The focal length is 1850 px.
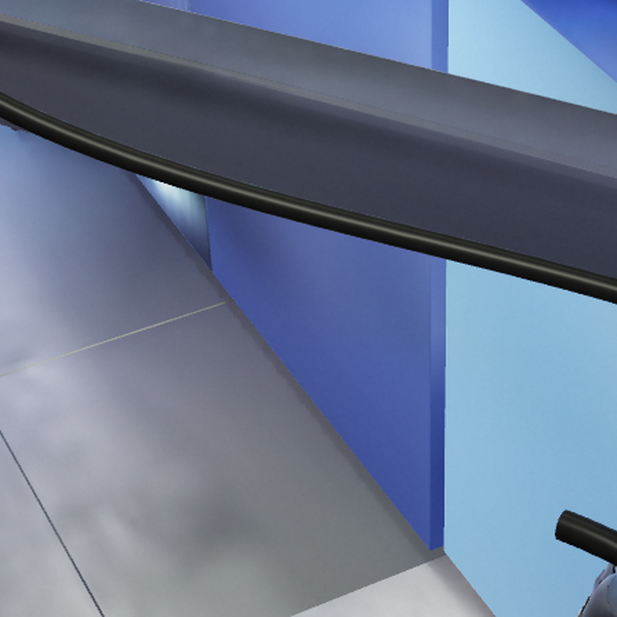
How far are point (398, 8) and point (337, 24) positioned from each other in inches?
4.42

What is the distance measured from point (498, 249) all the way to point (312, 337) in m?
1.348

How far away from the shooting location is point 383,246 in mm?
1440

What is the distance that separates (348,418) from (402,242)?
4.360 ft

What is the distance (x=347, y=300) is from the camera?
1547mm

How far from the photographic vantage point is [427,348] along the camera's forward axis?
1422 millimetres

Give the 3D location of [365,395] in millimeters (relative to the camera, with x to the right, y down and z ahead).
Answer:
(48, 74, 1577)

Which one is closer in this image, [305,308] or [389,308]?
[389,308]

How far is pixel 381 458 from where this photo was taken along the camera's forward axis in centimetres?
158.8

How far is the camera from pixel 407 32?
128.2 cm

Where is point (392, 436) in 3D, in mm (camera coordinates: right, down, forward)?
(70, 107, 1547)

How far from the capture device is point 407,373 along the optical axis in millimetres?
1474

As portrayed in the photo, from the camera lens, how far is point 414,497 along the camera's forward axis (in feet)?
5.064

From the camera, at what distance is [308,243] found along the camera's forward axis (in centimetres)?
159.0

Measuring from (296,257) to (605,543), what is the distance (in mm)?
1322

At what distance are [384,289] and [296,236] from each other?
0.562 feet

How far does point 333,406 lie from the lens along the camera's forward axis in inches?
65.33

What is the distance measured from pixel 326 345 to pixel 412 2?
17.42 inches

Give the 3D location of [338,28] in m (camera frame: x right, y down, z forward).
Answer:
(0.023, -0.211, 1.389)
